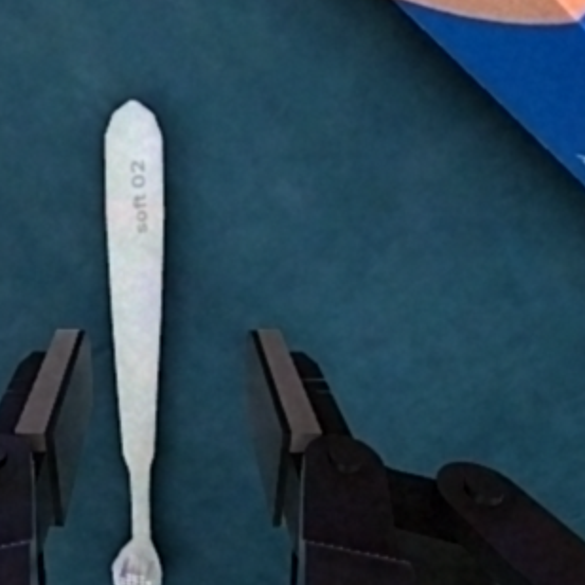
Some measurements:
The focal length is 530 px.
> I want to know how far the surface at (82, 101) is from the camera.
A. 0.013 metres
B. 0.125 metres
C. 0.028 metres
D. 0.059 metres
B
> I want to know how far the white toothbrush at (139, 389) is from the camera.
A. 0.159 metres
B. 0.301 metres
A
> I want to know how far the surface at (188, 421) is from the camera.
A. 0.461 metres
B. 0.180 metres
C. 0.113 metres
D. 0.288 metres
B
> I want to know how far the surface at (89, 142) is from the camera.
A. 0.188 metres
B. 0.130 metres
B
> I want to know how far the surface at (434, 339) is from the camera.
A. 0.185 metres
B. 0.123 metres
A
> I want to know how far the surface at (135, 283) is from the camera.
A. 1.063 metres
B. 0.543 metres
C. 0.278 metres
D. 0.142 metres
D
